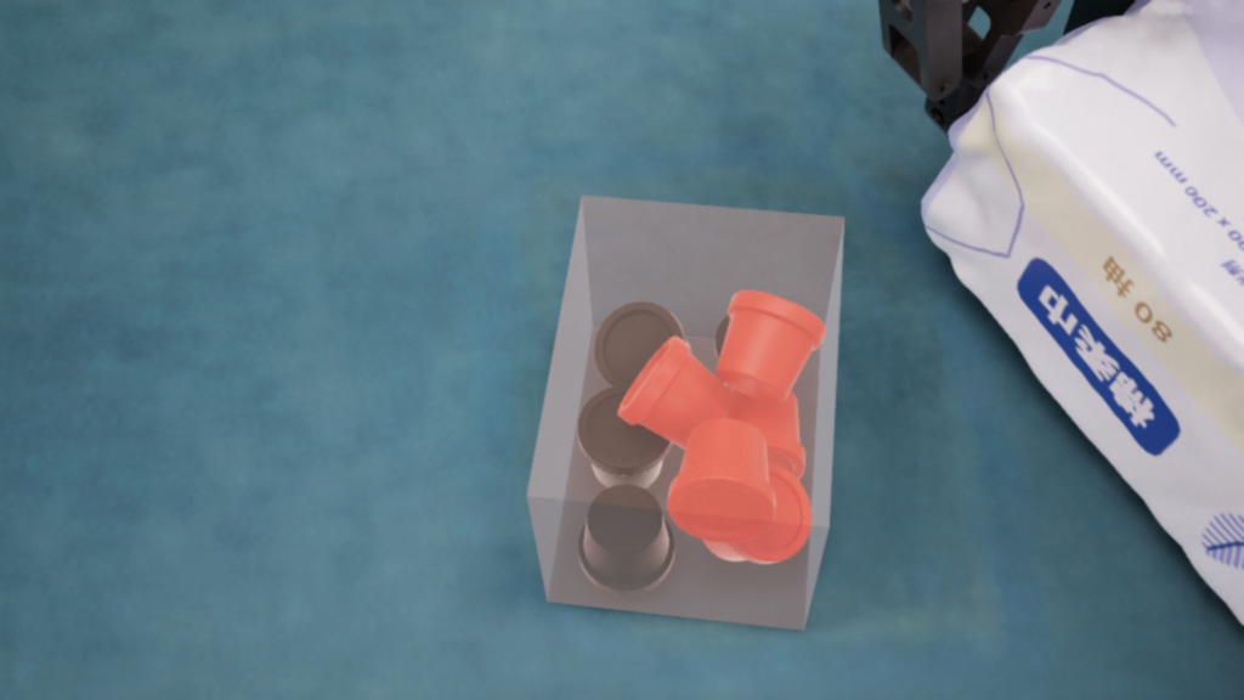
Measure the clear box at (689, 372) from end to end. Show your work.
Real span ≈ 13.1 cm
Endpoints: (669, 615), (703, 205)
Span in the image = √((703 - 669)² + (615 - 205)²) = 411 px
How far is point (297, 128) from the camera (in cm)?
54.8
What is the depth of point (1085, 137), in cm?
39.1
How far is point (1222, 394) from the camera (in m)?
0.376
